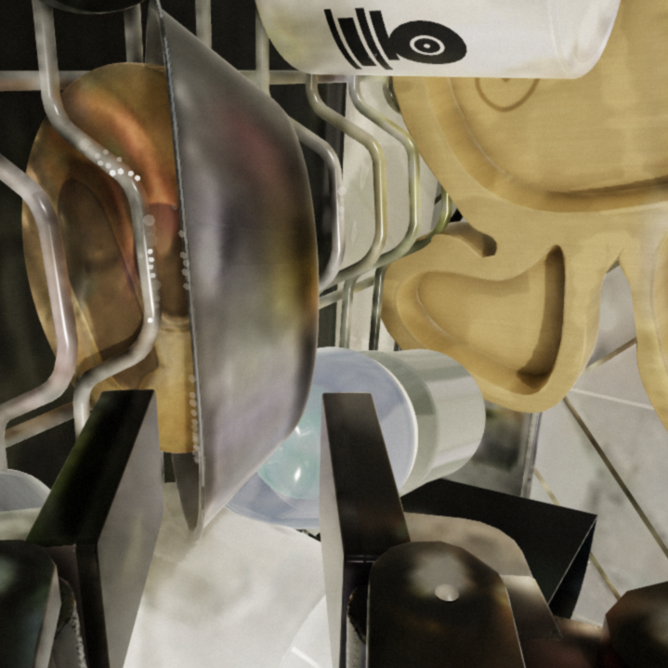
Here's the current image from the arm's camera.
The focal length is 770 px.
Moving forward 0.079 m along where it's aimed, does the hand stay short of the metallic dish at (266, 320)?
nope
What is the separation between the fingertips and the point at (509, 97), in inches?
Distance is 9.9 in.
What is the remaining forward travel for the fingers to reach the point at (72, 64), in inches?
7.2 in or so.
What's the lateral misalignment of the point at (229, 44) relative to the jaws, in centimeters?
Close to 1.3 cm left.
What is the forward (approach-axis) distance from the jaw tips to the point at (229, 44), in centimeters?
Roughly 25.3 cm.
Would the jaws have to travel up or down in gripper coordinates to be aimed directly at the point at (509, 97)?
Move up.
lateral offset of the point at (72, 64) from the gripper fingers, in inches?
Looks like 2.5 in left.
